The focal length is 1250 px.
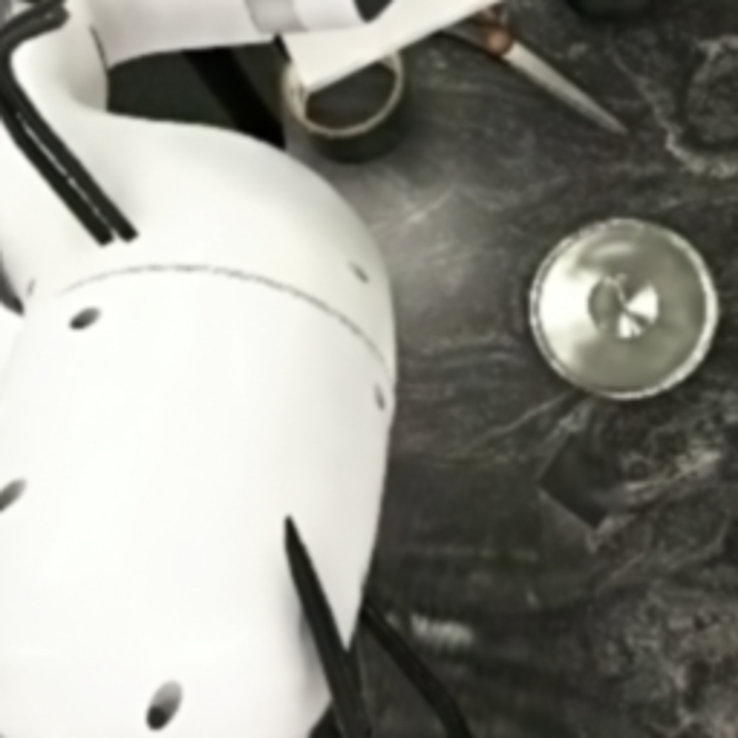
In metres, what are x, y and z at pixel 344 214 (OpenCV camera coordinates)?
(-0.007, -0.046, 0.367)

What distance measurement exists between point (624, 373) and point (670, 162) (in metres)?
0.152

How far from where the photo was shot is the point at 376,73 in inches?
35.05

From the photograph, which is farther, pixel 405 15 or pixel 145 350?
pixel 405 15

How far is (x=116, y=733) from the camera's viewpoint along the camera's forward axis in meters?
0.289

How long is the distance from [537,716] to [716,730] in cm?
10.7

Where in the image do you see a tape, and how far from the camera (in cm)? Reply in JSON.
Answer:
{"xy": [373, 139], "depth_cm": 84.5}

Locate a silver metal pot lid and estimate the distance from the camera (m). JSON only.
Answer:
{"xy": [652, 315], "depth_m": 0.802}

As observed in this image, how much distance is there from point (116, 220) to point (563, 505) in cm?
51.1

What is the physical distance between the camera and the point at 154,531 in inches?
11.29

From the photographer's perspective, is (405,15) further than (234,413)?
Yes

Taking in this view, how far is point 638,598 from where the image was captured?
77.4 centimetres

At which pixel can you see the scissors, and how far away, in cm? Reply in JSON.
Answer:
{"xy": [482, 24], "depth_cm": 87.6}

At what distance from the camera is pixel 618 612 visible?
774 mm

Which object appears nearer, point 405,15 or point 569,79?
point 405,15

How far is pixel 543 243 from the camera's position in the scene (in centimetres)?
83.7

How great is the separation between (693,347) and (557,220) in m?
0.127

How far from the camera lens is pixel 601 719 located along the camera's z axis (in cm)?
76.3

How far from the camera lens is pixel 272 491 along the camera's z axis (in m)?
0.300

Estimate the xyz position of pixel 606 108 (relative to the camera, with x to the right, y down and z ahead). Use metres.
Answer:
(0.165, -0.181, 0.850)
